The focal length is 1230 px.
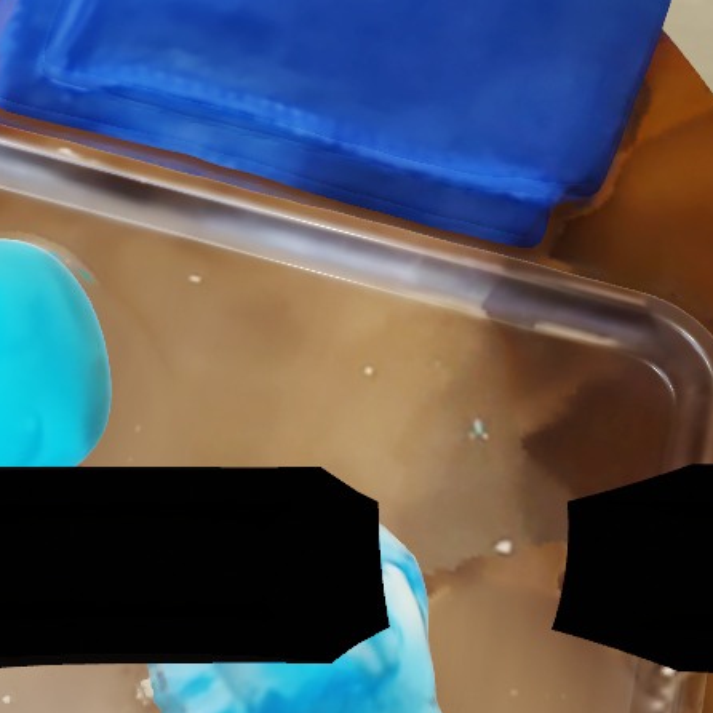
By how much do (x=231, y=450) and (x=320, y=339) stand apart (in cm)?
3.3

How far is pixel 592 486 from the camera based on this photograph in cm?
27.4

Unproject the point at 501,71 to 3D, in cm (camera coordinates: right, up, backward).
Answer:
(3.5, 7.0, -30.4)

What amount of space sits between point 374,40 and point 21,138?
90mm

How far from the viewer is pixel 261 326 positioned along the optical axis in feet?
0.920

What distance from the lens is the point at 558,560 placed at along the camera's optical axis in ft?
0.876

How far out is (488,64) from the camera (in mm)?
305

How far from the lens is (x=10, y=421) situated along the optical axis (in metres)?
0.231

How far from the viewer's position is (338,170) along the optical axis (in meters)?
0.297

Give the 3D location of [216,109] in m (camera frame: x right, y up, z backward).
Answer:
(-0.034, 0.060, -0.293)

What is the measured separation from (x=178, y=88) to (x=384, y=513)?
11.2cm

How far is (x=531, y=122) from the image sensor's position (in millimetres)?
299

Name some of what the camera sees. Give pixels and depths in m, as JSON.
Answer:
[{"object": "blue dough ball", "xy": [0, 355], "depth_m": 0.231}, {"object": "blue cloth", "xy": [446, 83], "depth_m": 0.302}]

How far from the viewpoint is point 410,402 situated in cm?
27.7
